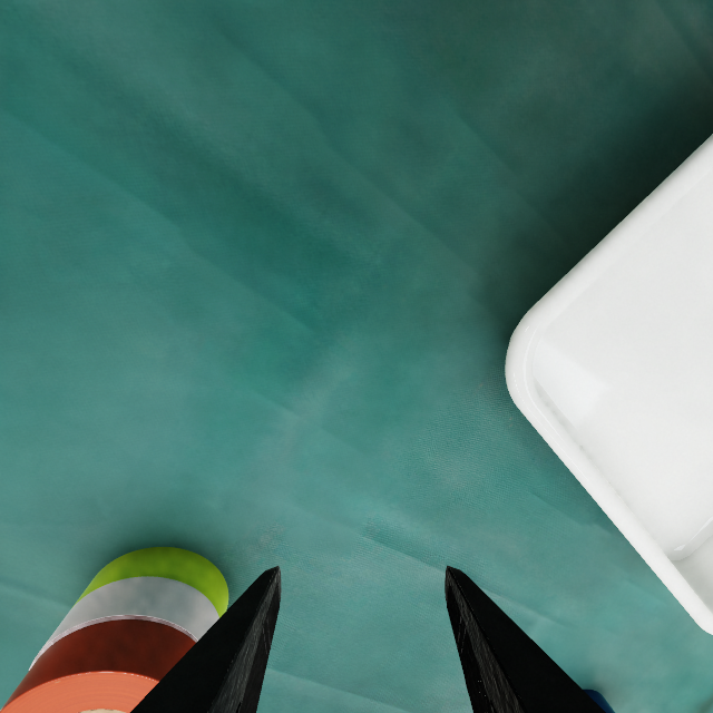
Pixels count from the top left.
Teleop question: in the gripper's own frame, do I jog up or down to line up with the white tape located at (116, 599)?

down

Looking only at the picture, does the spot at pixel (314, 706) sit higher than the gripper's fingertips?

no

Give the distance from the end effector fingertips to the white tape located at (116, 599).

approximately 13.8 cm

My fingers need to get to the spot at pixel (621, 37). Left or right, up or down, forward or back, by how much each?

13.4 cm right, 20.3 cm up, 12.5 cm forward

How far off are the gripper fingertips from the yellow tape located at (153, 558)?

approximately 14.7 cm

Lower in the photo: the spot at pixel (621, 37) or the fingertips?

the fingertips

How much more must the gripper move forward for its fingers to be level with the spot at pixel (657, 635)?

approximately 14.5 cm

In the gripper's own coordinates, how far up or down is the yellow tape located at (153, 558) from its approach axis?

6.4 cm down

